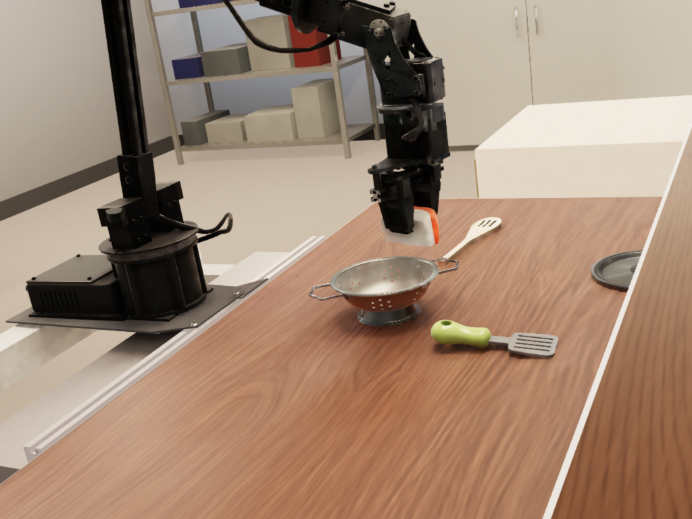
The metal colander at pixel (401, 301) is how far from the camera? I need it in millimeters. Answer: 734
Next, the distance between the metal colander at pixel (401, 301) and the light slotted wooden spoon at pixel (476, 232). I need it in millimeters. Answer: 241
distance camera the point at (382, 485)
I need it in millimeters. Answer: 525
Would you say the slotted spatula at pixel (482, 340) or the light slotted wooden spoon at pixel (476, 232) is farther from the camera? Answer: light slotted wooden spoon
